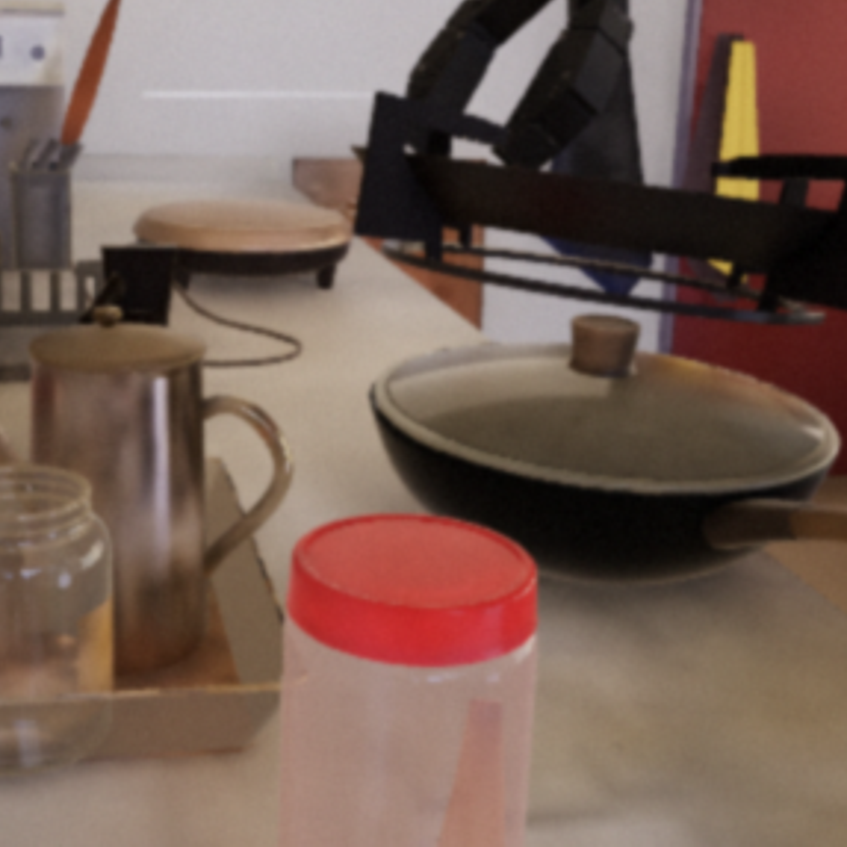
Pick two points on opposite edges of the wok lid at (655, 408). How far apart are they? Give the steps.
Actual size ≈ 32.4 cm
Edges: (380, 374), (837, 431)
Apparent size = √((837 - 380)² + (431 - 374)²) = 461 px
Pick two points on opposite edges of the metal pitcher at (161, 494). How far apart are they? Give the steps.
Actual size ≈ 17.8 cm
Edges: (159, 371), (164, 669)
Apparent size = √((164 - 159)² + (669 - 371)²) = 298 px
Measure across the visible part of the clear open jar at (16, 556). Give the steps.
Actual size ≈ 12.5 cm
Edges: (16, 463), (16, 696)
Apparent size = 696 - 463 = 233 px
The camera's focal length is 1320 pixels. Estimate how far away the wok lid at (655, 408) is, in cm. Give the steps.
Distance = focal length · actual size / apparent size = 1320 · 32.4 / 461 = 92.8 cm
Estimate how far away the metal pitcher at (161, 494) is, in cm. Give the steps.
Distance = focal length · actual size / apparent size = 1320 · 17.8 / 298 = 78.8 cm
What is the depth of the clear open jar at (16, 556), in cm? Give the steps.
Distance = focal length · actual size / apparent size = 1320 · 12.5 / 233 = 70.8 cm
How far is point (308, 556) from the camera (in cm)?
51.3
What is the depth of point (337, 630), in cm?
47.9
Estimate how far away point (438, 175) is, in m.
0.538
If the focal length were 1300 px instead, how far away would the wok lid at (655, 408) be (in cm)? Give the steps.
Distance = focal length · actual size / apparent size = 1300 · 32.4 / 461 = 91.4 cm
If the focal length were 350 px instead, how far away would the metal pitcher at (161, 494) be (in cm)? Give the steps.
Distance = focal length · actual size / apparent size = 350 · 17.8 / 298 = 20.9 cm
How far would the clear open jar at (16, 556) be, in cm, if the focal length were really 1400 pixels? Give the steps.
Distance = focal length · actual size / apparent size = 1400 · 12.5 / 233 = 75.1 cm
